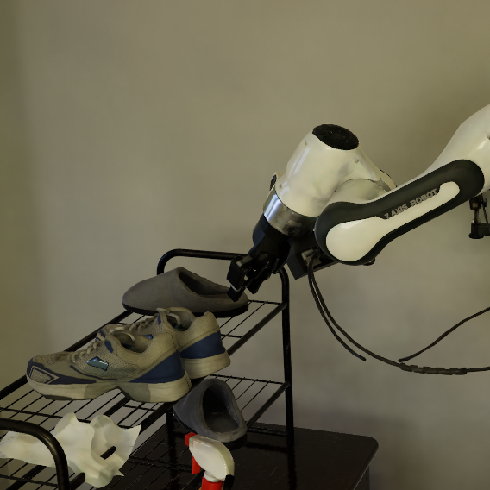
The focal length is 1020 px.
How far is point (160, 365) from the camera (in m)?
1.625
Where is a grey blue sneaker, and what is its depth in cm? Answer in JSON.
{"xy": [151, 361], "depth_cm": 161.8}
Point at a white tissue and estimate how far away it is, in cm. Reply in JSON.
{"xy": [98, 436], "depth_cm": 150.0}
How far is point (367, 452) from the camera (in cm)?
213.5
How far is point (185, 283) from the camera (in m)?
2.073
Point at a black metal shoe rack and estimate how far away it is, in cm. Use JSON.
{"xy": [289, 393], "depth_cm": 214.7}
